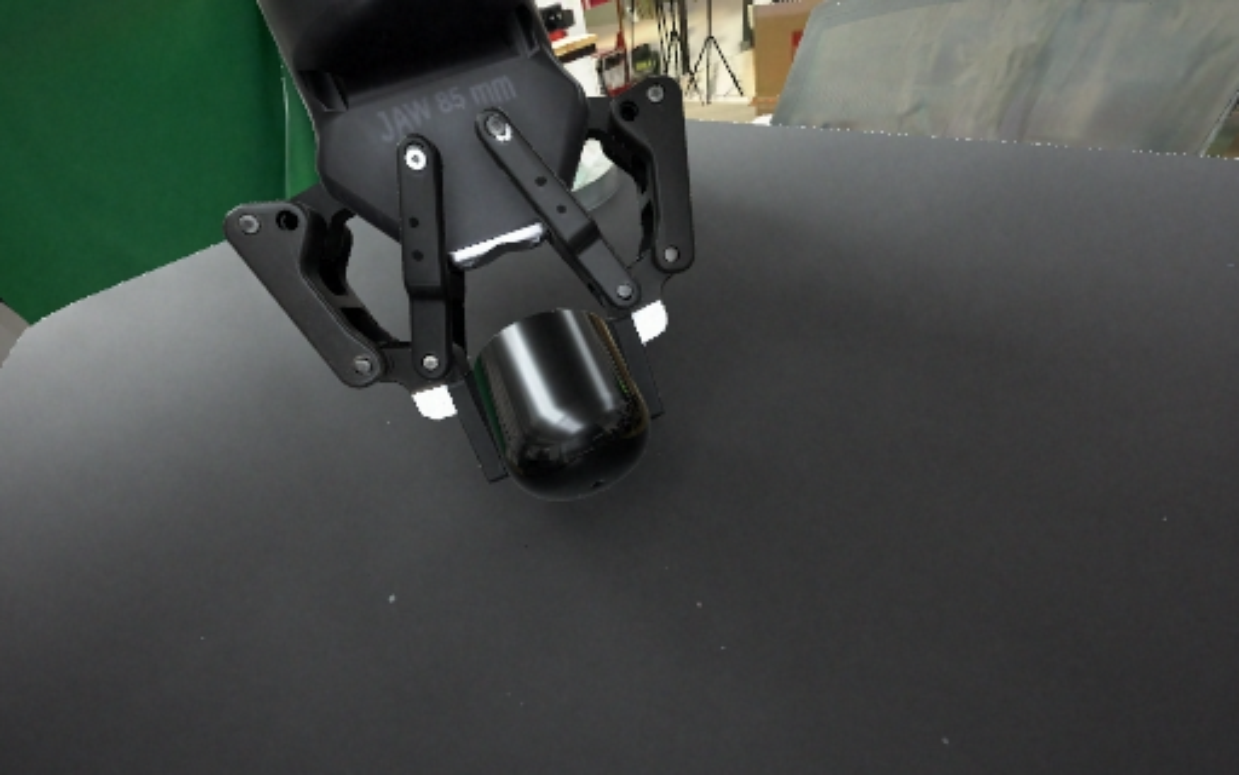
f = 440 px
The black lid at (560, 420) measures 4.8 centimetres across.
The picture puts the black lid at (560, 420) at a depth of 12.6 centimetres.
